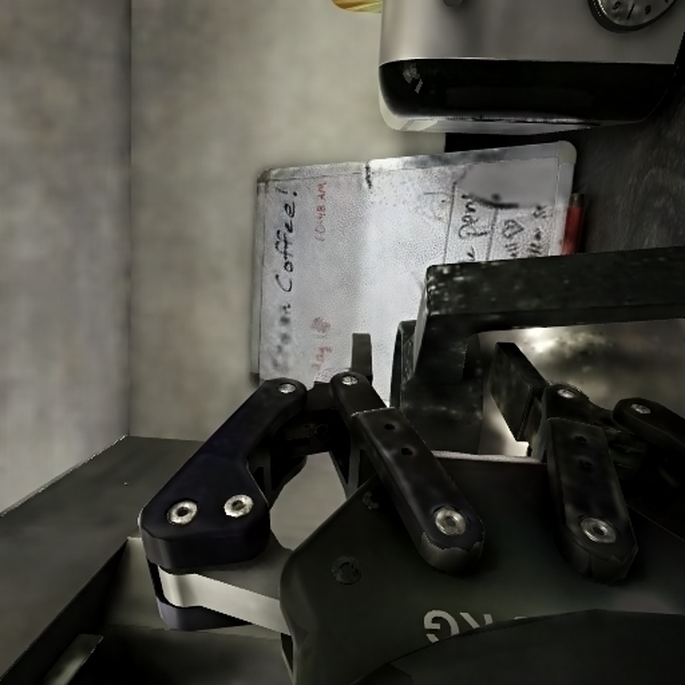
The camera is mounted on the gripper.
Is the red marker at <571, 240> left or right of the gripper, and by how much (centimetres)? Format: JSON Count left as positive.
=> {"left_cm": -16}
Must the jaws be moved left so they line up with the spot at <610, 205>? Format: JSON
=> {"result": false}
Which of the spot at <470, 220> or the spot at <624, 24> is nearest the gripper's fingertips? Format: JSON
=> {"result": "spot at <624, 24>"}
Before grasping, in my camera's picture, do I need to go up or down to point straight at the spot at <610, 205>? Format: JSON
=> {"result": "up"}
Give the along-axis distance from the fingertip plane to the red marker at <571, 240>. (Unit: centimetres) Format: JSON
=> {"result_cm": 22}
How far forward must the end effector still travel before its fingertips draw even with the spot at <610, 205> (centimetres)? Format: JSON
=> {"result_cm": 19}
